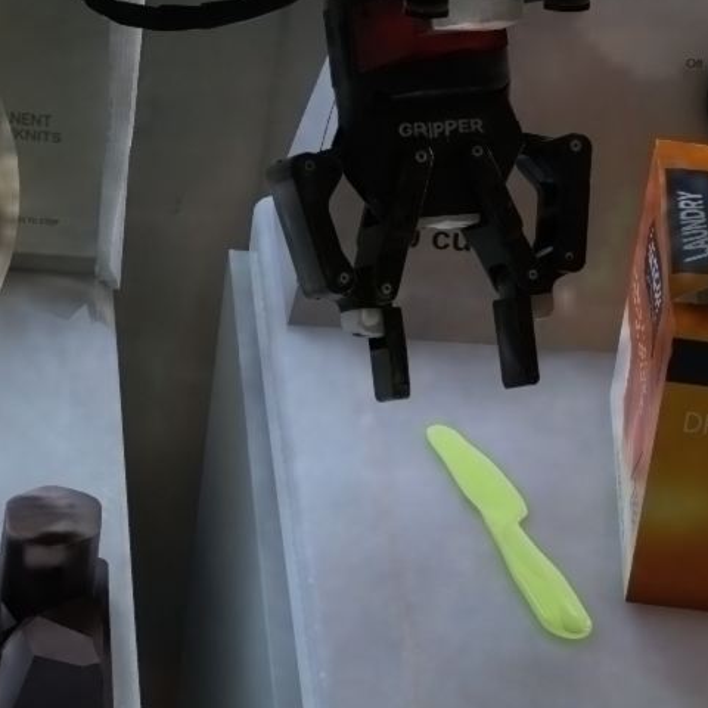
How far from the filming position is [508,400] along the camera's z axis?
1704mm

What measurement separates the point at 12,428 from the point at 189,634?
33.9 centimetres

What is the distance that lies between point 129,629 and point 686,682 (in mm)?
219

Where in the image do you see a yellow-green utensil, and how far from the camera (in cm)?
(491,488), 162.3 cm

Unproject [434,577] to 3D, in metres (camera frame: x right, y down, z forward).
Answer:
(0.032, 0.090, 1.558)

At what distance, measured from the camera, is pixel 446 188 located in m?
1.584

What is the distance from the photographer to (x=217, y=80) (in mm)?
2041

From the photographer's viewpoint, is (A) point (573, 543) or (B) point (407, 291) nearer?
(A) point (573, 543)

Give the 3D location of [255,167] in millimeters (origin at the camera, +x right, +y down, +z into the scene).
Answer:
(-53, -100, 2066)

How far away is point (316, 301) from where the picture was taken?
1739mm

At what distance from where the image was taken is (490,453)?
1.658m

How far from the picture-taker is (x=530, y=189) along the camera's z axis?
175.0cm

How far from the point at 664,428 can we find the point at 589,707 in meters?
0.118

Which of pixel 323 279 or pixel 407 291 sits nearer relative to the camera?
pixel 323 279

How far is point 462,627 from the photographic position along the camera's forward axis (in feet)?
5.004

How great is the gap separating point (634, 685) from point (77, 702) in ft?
0.783

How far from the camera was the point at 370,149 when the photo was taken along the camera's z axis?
5.154 feet

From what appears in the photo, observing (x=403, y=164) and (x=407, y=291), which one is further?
(x=407, y=291)
